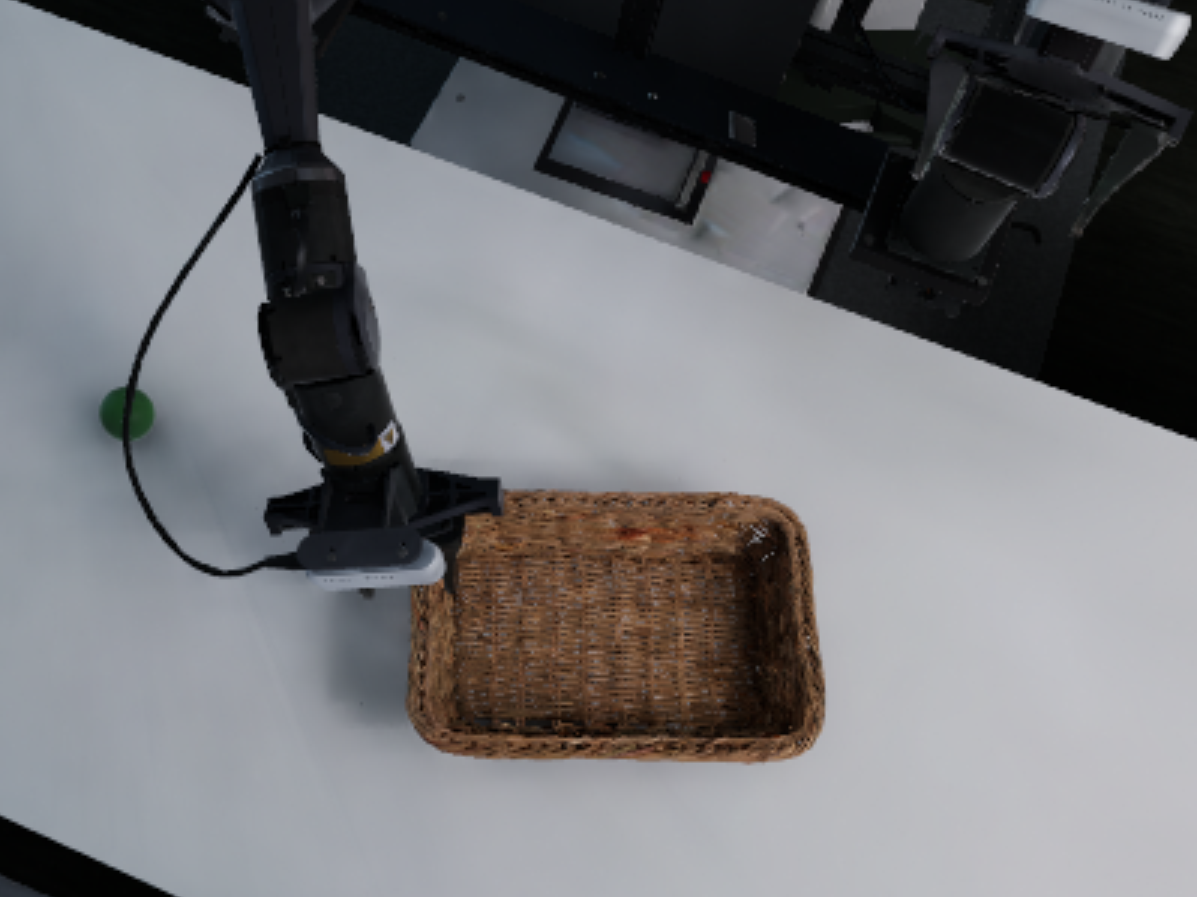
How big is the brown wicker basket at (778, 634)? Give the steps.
Real size ≈ 29.9 cm
Edge pixels: (411, 621), (818, 630)
Size in pixels = √((818 - 411)² + (630 - 621)²) = 407 px
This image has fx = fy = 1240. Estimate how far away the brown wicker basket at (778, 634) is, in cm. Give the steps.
Distance from the camera = focal length × real size / size in pixels = 1240 × 29.9 / 407 = 91.1 cm
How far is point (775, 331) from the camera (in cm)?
108.2
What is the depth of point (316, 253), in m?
0.72
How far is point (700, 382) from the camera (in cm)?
106.0
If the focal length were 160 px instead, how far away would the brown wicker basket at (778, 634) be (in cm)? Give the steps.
Distance from the camera = focal length × real size / size in pixels = 160 × 29.9 / 407 = 11.8 cm
